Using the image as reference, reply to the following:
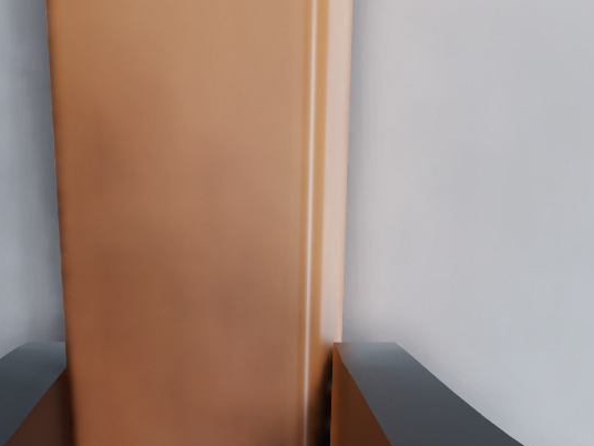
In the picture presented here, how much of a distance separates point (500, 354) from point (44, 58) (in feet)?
0.183

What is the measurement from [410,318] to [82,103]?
4.6 cm

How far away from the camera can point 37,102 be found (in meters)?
0.118

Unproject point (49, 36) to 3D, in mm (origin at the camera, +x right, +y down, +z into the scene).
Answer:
(-19, -14, 87)

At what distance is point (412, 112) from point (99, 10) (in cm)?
3.7

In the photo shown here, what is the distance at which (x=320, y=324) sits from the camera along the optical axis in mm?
99

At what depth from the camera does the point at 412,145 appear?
0.113 m

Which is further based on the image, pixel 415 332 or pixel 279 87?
pixel 415 332

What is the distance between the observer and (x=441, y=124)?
4.41 inches

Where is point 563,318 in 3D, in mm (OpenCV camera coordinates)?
(27, 10, 116)

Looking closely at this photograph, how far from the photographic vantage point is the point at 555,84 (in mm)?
109

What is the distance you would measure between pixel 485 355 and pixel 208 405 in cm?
3.4

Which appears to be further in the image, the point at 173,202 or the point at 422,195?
the point at 422,195

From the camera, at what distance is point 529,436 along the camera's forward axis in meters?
0.121

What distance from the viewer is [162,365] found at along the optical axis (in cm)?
9.6

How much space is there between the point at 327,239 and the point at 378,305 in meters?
0.021

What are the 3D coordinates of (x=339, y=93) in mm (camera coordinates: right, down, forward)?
(4, -11, 102)

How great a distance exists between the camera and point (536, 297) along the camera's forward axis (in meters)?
0.116

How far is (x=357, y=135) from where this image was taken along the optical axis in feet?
0.372
